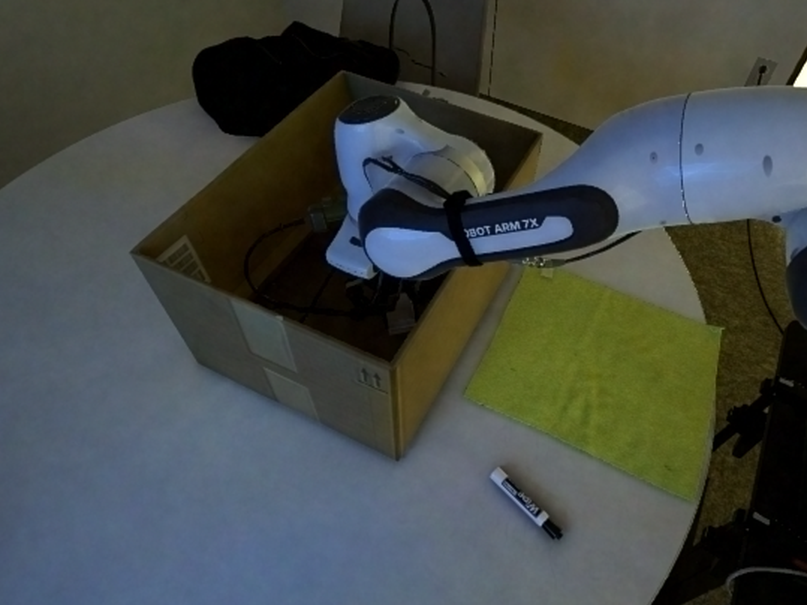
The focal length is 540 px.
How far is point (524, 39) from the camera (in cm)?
234.1
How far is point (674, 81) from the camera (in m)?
2.170
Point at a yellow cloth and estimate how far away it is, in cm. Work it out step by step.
Location: (590, 346)
Edges: (501, 320), (711, 417)
Size in pixels = √((711 - 501)² + (417 - 320)²) = 231 px
True size ≈ 35.9 cm
Distance from the camera = focal length · true size / size in pixels = 540 · 35.9 / 231 = 83.9 cm
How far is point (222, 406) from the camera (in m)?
0.811
